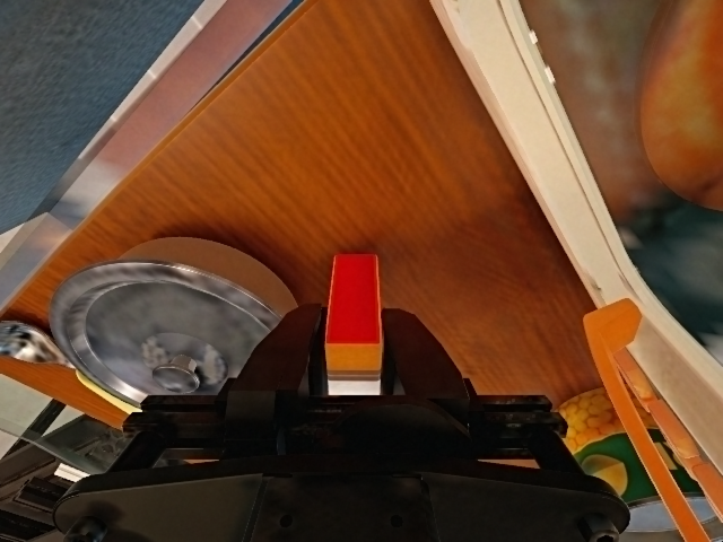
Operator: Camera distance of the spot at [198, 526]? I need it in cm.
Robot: Close to 6.1 centimetres.
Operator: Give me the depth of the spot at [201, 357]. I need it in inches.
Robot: About 5.4 inches.
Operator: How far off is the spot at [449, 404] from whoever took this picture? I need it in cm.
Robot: 7.1 centimetres.
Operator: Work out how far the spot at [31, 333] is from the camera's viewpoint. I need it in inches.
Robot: About 6.9 inches.
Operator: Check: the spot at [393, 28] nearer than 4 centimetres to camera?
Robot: no
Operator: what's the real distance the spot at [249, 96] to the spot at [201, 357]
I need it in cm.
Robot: roughly 9.9 centimetres
